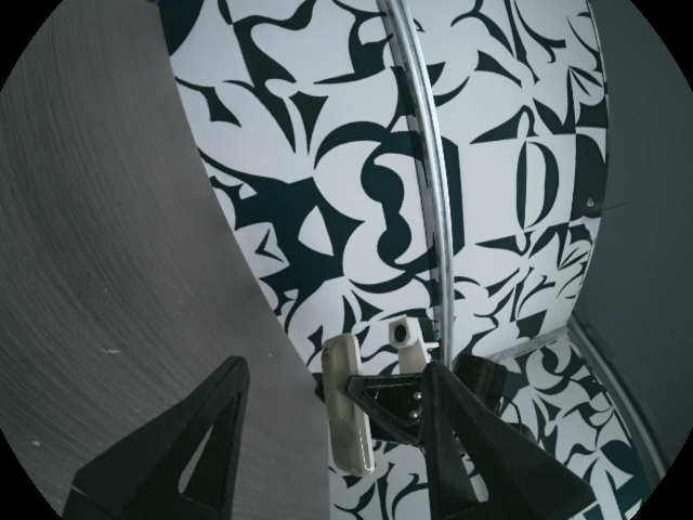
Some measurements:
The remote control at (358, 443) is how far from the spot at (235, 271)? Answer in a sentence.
The Euclidean distance from the spot at (235, 271) to the remote control at (358, 443) measures 36.7 centimeters.
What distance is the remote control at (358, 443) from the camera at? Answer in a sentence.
The photo places the remote control at (358, 443) at a depth of 17.9 centimeters.
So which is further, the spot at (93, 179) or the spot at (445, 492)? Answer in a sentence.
Between the spot at (93, 179) and the spot at (445, 492), the object deeper in the scene is the spot at (93, 179).
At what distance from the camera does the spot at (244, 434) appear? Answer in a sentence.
The distance between the lens and the spot at (244, 434) is 31.6 centimeters.
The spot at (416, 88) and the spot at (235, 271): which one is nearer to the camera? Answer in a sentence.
Of the spot at (235, 271) and the spot at (416, 88), the one nearer the lens is the spot at (416, 88).
